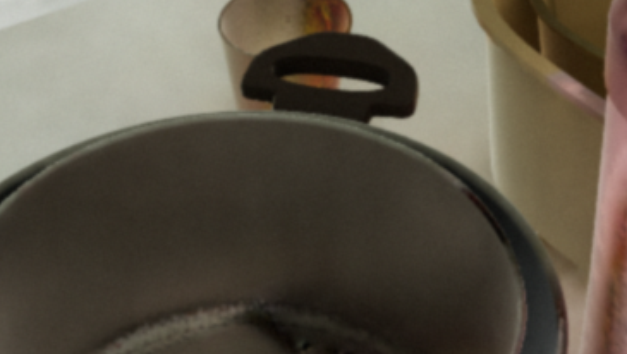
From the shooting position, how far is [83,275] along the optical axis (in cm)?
64.6

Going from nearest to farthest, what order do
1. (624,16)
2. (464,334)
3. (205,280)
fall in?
1. (624,16)
2. (464,334)
3. (205,280)

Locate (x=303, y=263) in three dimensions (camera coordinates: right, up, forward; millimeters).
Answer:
(-4, -37, 675)

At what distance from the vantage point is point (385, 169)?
627 millimetres

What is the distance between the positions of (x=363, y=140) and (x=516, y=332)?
11.3cm

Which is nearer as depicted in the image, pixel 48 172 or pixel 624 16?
pixel 624 16

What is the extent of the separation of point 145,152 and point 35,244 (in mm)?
58

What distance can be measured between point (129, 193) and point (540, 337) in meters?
0.174

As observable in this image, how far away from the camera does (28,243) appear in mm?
612

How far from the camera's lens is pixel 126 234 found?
65.1 centimetres

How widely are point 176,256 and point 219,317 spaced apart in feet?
0.123

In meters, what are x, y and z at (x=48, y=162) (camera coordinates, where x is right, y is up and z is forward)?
(-0.110, 0.006, 0.655)

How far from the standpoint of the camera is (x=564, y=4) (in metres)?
0.776

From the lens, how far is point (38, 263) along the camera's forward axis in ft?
2.039

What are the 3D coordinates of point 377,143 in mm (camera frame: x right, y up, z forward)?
(25, 13, 622)

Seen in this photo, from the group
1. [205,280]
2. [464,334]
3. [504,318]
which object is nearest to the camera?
[504,318]

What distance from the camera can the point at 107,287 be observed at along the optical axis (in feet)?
2.163

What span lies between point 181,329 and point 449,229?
0.454ft

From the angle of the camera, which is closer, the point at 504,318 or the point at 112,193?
the point at 504,318

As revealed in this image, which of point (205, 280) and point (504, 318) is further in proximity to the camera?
point (205, 280)

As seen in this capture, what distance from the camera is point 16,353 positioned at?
2.040ft

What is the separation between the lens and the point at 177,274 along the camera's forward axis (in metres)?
0.675

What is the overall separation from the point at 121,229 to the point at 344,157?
0.318ft
